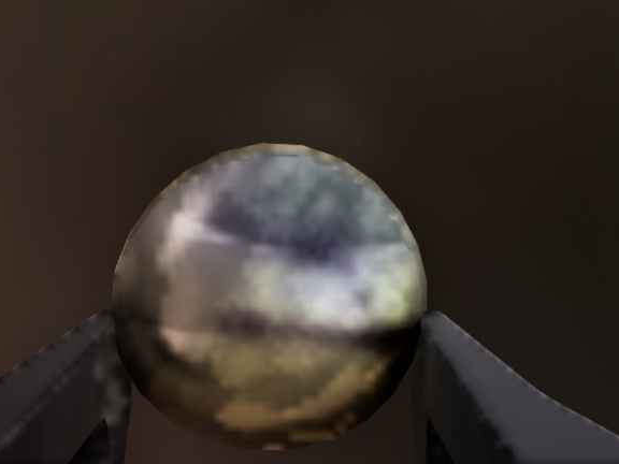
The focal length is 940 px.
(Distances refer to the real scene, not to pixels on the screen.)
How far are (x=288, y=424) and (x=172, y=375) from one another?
0.051 ft

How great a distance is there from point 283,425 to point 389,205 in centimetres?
3.0

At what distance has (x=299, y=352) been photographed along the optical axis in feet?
0.369

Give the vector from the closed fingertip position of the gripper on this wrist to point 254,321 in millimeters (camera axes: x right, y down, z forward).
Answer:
(-1, -5, -13)

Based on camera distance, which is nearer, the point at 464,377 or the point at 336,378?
the point at 464,377

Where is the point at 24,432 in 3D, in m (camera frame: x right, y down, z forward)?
(-0.025, 0.018, 0.082)

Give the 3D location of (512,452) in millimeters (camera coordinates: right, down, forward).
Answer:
(16, 17, 74)

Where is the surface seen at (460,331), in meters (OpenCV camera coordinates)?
(0.018, 0.012, 0.110)

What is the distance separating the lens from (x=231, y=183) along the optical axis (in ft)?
0.367

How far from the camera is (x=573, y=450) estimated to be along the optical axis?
75 millimetres

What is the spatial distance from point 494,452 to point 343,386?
0.038 meters

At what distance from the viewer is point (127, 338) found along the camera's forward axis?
115 millimetres

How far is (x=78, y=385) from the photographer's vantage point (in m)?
0.099

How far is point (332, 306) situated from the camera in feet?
0.366

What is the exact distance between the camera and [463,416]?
0.090 meters

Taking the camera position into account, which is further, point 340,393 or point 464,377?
point 340,393

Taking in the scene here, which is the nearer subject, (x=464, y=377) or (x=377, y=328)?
(x=464, y=377)

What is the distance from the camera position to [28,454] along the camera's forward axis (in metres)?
0.084

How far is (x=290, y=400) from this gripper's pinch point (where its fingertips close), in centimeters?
1.2

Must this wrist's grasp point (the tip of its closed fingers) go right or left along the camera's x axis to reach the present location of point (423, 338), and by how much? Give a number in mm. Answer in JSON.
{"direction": "right", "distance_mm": 19}

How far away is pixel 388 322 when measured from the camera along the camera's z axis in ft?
0.375

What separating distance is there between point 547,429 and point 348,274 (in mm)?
38

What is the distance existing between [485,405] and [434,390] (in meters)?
0.020

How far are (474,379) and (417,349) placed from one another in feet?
0.093
